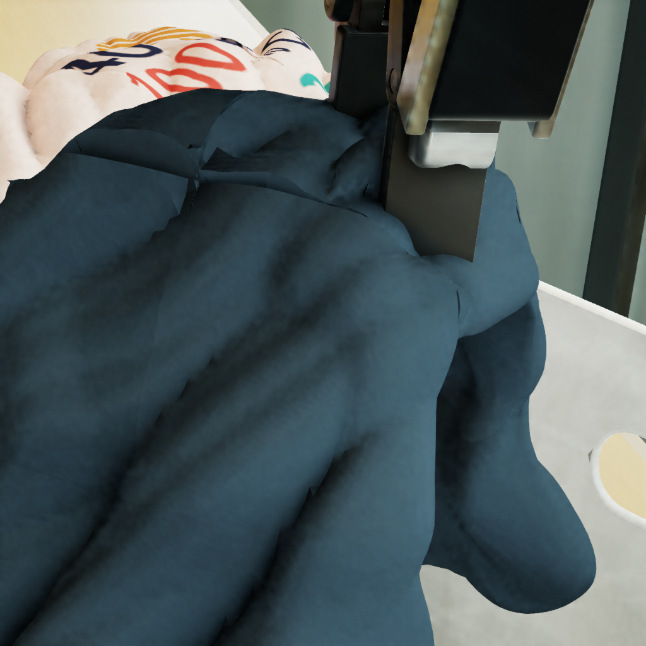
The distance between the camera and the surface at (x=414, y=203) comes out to 0.491 m.
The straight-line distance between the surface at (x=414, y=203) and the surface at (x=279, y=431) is 0.059 m.
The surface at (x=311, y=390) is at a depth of 0.478 m.
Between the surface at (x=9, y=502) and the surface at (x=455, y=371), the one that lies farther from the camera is the surface at (x=455, y=371).
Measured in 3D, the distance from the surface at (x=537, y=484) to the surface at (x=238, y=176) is 0.142 m.
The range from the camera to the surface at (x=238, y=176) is 0.498 m.
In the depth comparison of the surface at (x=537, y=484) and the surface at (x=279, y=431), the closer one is the surface at (x=279, y=431).
